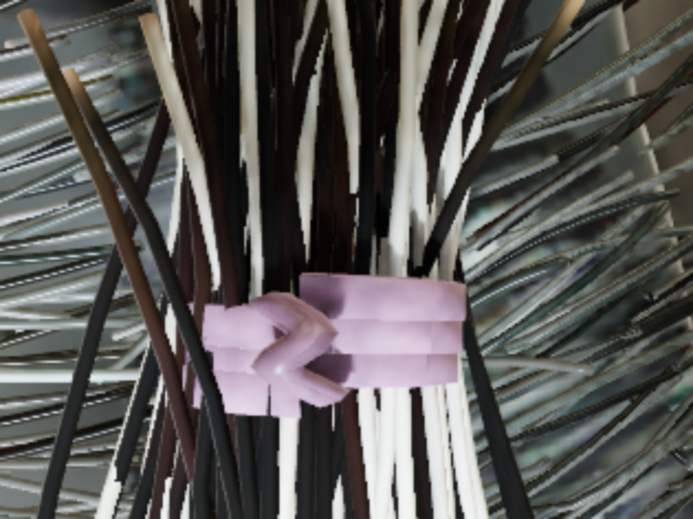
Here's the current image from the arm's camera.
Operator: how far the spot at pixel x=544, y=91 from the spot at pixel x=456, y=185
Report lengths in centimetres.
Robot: 5cm
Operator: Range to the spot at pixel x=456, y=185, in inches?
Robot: 4in
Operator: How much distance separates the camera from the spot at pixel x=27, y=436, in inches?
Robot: 5in
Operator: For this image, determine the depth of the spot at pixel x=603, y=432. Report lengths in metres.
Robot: 0.12m
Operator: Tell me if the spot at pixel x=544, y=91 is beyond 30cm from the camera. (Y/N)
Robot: N
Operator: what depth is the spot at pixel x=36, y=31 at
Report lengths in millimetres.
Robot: 93mm
